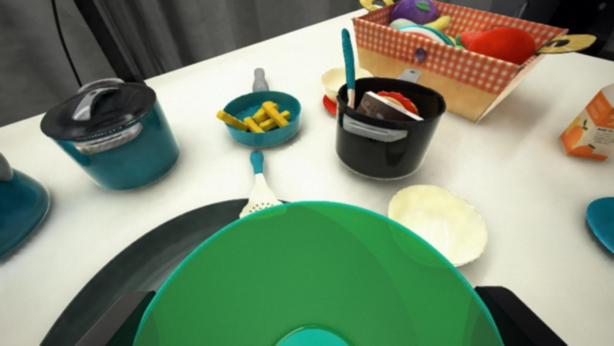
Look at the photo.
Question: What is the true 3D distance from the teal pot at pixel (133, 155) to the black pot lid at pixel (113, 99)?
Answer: 0.065 meters

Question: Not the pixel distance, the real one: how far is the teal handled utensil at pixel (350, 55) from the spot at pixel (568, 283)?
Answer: 0.302 meters

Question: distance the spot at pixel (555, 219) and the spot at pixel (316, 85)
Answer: 0.381 meters

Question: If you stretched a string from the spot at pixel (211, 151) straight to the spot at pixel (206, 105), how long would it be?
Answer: 0.124 meters

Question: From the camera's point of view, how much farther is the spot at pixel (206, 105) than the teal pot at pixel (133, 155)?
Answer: 0.156 meters

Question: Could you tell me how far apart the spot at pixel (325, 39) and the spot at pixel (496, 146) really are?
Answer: 0.453 meters

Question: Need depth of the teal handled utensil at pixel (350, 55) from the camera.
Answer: 0.304 meters

